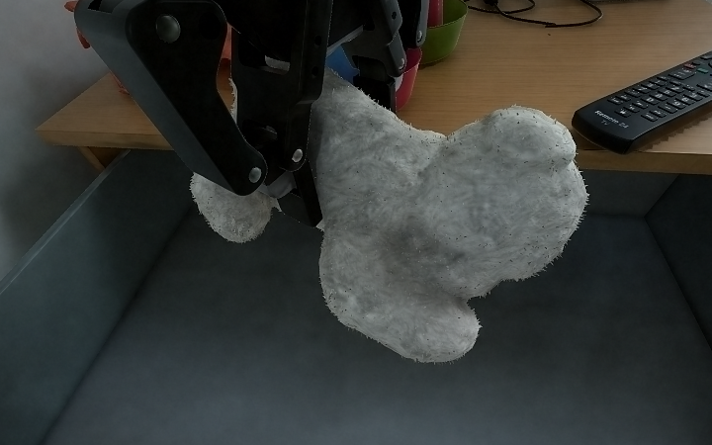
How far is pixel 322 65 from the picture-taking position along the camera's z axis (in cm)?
10.8

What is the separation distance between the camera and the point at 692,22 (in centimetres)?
42.6

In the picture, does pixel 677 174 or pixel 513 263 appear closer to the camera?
pixel 513 263

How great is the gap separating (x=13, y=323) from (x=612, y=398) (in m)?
0.617

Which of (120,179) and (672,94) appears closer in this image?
(672,94)

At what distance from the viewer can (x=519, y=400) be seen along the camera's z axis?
1.310ft

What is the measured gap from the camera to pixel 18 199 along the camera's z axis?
451 mm

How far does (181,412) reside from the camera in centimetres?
40.8

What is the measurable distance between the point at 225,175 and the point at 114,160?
0.453 m

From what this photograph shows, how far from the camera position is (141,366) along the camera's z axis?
1.448 ft

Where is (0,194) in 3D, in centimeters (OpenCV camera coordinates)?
(-45.9, -3.8, 42.9)

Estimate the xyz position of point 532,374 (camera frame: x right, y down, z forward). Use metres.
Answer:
(0.193, 0.165, 0.414)

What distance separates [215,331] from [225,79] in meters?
0.324

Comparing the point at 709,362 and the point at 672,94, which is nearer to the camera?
the point at 672,94

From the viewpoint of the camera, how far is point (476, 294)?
13.6 cm

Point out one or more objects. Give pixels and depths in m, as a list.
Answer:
- black remote control (674, 89): 0.295 m
- white plush toy (401, 273): 0.136 m

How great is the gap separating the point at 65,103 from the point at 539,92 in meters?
0.635

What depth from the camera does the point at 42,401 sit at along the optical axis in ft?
1.278
